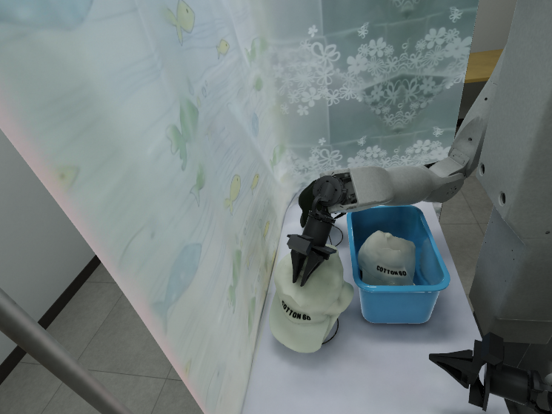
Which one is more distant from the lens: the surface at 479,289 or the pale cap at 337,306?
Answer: the surface at 479,289
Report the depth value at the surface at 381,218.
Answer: 1013 millimeters
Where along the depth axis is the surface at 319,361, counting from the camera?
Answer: 816 millimeters
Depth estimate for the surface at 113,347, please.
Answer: 1822 millimeters
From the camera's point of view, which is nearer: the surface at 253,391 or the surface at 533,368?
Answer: the surface at 253,391
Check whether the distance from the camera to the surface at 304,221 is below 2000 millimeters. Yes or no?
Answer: yes
